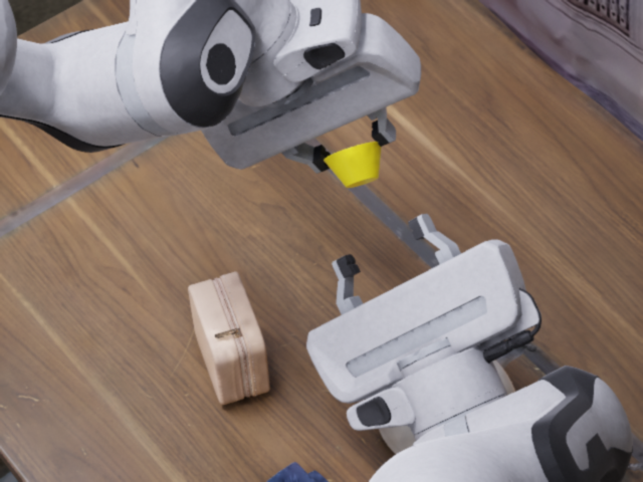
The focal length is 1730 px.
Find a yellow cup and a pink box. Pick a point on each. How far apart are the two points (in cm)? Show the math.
Yellow cup: at (353, 165), depth ≈ 151.5 cm
Pink box: at (232, 349), depth ≈ 160.4 cm
Offset in the image plane ≈ 20.1 cm
Depth offset = 160.4 - 151.5 = 8.9 cm
Distance = sqrt(offset in the image plane^2 + depth offset^2) = sqrt(20.1^2 + 8.9^2) = 22.0 cm
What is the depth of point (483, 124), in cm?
188.1
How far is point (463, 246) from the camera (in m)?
1.787
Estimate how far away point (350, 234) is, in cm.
179.7
